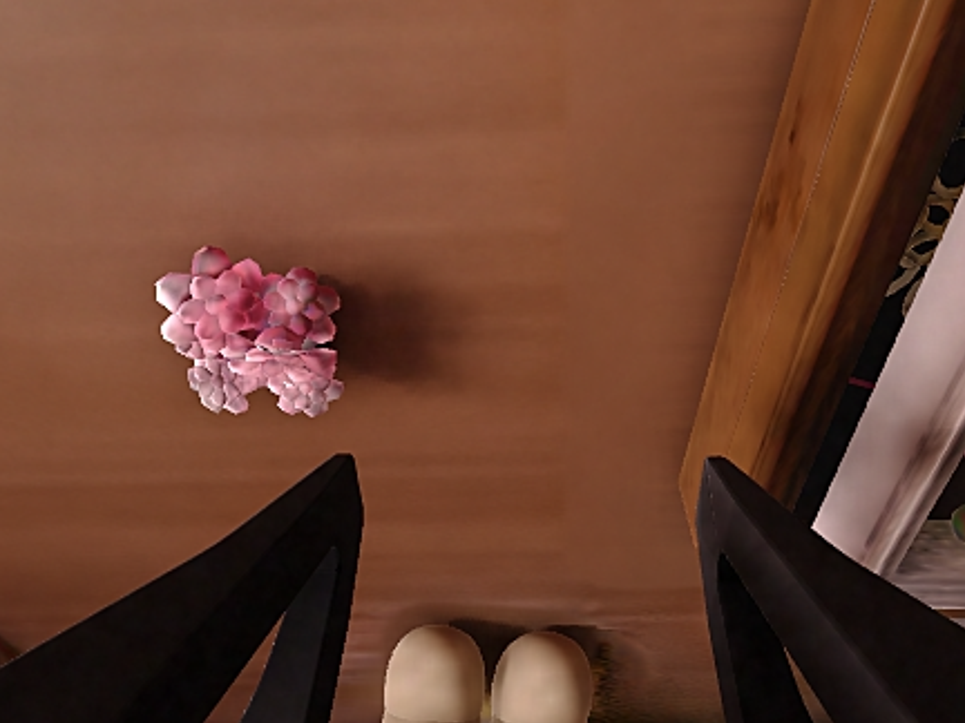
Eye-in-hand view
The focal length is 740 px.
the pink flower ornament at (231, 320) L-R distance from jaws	7.0 cm left
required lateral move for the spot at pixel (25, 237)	left
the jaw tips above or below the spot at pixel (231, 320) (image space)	below
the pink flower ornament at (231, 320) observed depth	17.4 cm
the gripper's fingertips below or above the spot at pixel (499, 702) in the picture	above
